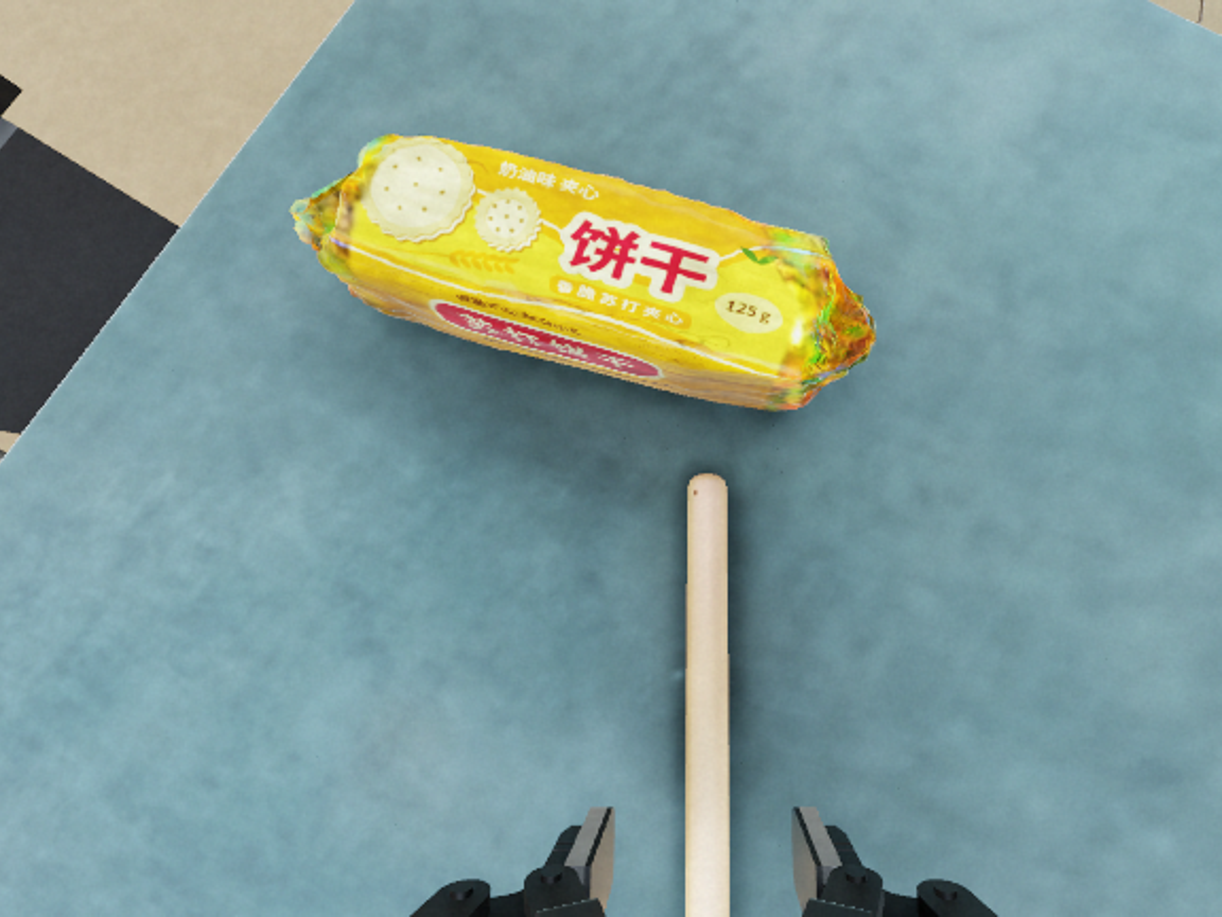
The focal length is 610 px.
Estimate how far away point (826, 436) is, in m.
0.243
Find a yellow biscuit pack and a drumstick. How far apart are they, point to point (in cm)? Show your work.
Yellow biscuit pack: pixel (391, 234), depth ~ 19.5 cm
Drumstick: pixel (713, 839), depth ~ 20.6 cm
Offset in the image plane ~ 22.7 cm
Depth offset = 20.6 - 19.5 = 1.1 cm
Total distance = sqrt(offset in the image plane**2 + depth offset**2) = sqrt(22.7**2 + 1.1**2) = 22.7 cm
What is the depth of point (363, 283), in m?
0.207
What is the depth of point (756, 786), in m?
0.223
